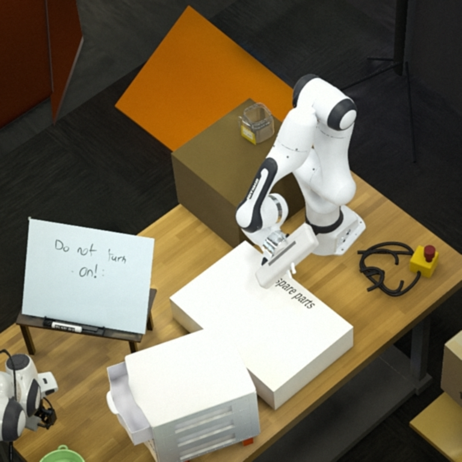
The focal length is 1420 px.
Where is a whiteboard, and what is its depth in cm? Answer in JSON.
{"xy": [66, 277], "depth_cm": 441.5}
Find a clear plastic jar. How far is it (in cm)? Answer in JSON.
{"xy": [252, 131], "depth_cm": 471.0}
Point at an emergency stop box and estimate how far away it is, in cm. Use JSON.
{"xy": [420, 260], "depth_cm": 466.5}
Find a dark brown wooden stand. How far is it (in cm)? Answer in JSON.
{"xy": [120, 335], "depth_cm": 440.6}
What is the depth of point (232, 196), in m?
4.626
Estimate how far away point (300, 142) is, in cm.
426.7
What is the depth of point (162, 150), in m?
6.091
